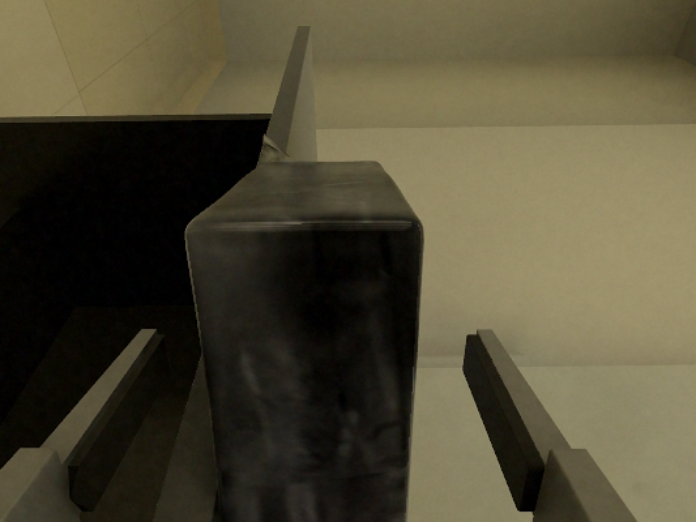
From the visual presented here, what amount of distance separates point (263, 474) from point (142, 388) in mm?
36

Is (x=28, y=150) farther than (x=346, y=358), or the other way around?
(x=28, y=150)

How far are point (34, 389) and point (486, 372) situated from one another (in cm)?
69.0

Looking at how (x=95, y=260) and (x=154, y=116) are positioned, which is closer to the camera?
(x=154, y=116)

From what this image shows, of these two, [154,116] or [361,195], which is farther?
[154,116]

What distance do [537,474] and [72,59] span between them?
157.1cm

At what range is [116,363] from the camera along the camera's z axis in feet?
0.36

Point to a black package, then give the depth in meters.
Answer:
(270,259), 0.093 meters

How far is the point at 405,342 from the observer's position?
10.1 cm

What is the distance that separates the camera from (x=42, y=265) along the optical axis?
0.65 m

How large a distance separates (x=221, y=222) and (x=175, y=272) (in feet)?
2.10

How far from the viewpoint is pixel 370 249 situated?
0.09 m

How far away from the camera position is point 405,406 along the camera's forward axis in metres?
0.11

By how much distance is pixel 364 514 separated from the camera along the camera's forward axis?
0.12 meters

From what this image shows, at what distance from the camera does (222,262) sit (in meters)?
0.09

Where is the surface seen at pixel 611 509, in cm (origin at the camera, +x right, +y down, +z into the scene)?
(4.0, 3.8, 7.0)

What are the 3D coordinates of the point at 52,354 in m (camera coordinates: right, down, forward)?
(-0.428, 0.135, 0.653)

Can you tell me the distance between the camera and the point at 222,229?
0.09 meters
